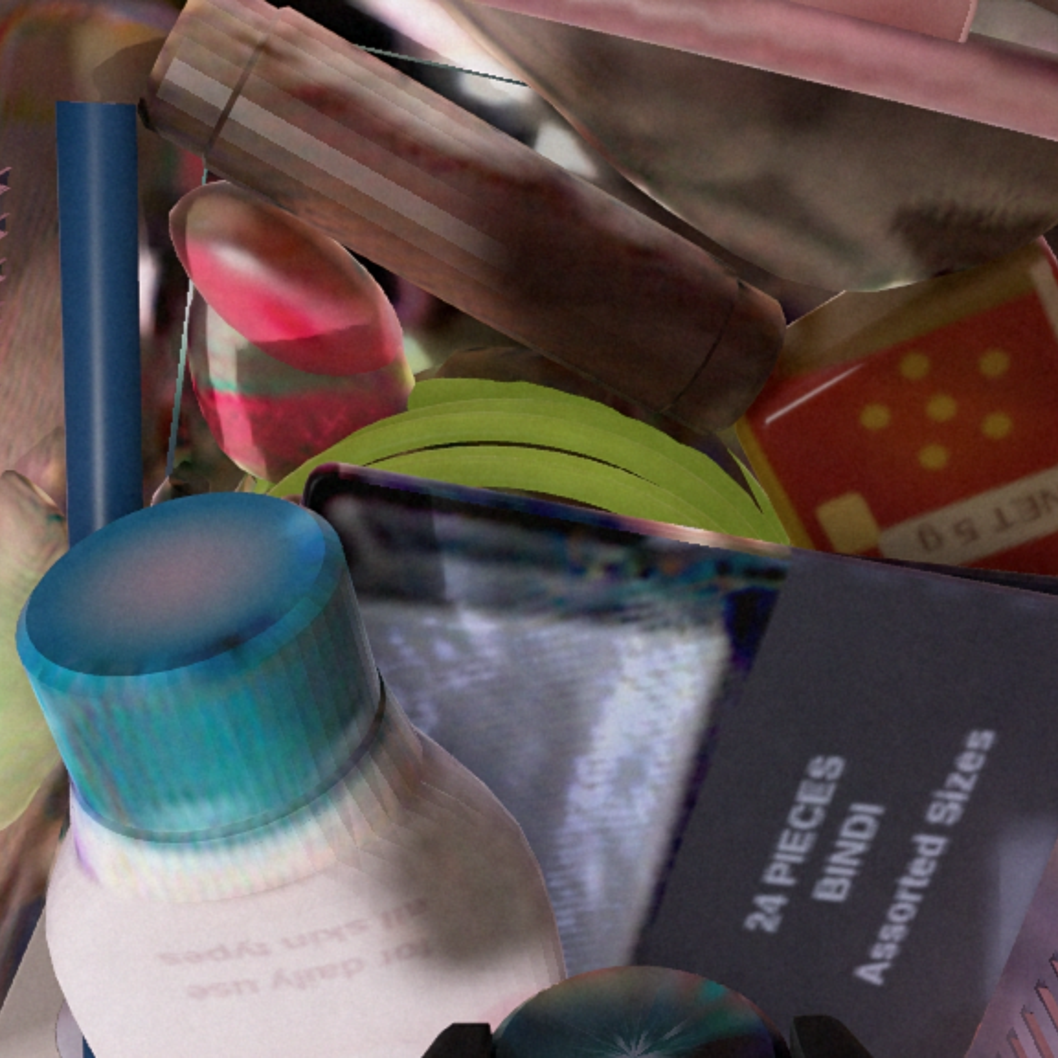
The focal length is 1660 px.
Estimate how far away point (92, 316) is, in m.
0.151
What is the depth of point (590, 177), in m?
0.168
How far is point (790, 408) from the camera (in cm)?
16.4
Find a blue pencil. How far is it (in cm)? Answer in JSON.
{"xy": [103, 491], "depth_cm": 15.5}
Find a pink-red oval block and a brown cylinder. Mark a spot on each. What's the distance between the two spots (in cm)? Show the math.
Pink-red oval block: at (305, 324), depth ≈ 16.5 cm
Brown cylinder: at (614, 276), depth ≈ 15.7 cm
Offset across the image ≈ 3.0 cm
Depth offset = 16.5 - 15.7 = 0.8 cm
Distance = √(offset across the image² + depth offset²) = √(3.0² + 0.8²) = 3.1 cm
